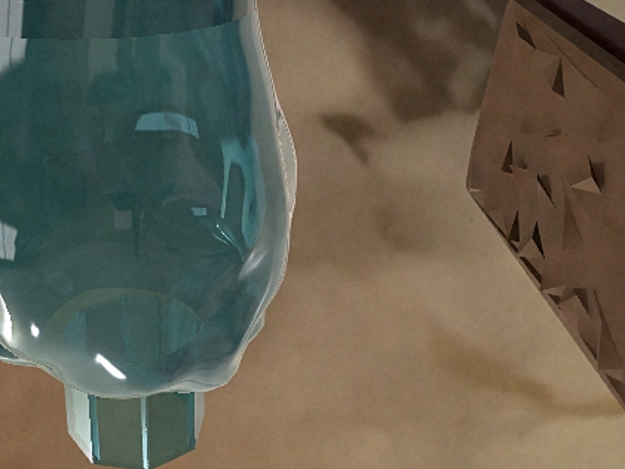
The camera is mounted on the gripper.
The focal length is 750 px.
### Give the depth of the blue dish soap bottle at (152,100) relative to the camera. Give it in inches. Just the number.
3.2

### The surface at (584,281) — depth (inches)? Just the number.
2.7

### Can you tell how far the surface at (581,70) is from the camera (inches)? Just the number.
2.6

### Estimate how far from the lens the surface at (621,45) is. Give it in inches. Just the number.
2.6

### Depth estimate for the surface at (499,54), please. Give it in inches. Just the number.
3.1

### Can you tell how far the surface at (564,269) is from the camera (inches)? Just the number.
2.8

